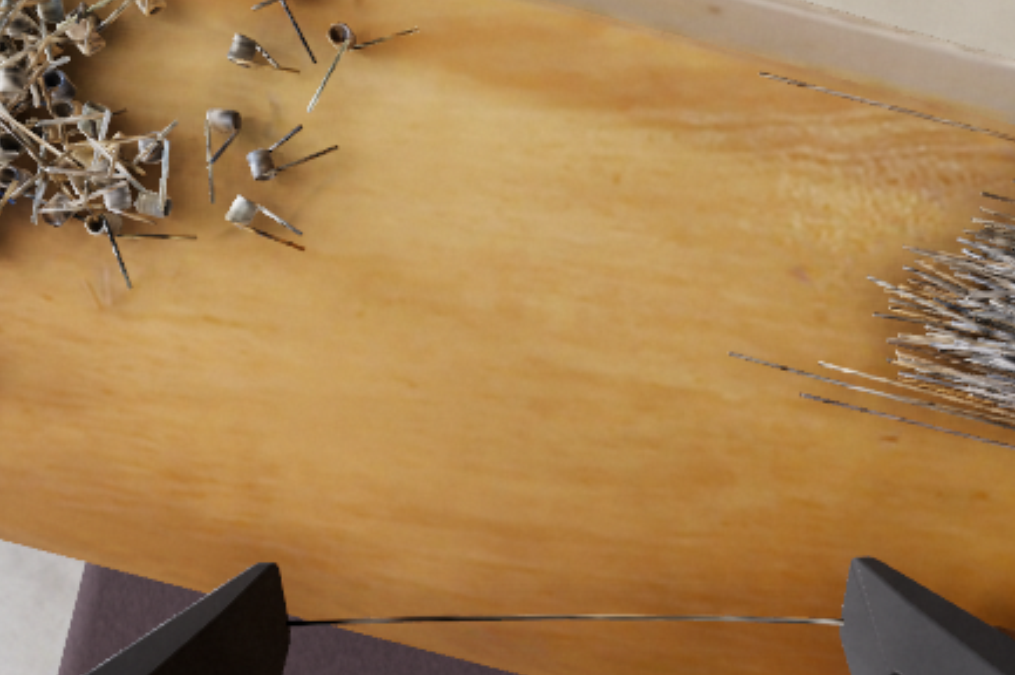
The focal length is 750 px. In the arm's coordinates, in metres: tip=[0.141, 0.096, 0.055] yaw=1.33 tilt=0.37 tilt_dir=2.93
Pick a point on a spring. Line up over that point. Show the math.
Spring: at (263, 169)
Where the gripper would land: (563, 526)
Offset right in the picture ≈ -0.052 m
Offset up in the picture ≈ 0.064 m
Picture right, in the arm's axes = (cos(yaw), sin(yaw)) = (cos(1.33), sin(1.33)) = (0.238, 0.971)
Picture up, in the arm's axes = (-sin(yaw), cos(yaw)) = (-0.971, 0.238)
Move = offset right × picture right + offset up × picture up = -0.052 × (0.238, 0.971) + 0.064 × (-0.971, 0.238) = (-0.075, -0.035) m
New position = tip + move = (0.141, 0.096) + (-0.075, -0.035) = (0.066, 0.061) m
Length of the move = √((-0.075)² + (-0.035)²) = 0.083 m
Already lined up (within 0.02 m)? 0.083 ≥ 0.02, so no
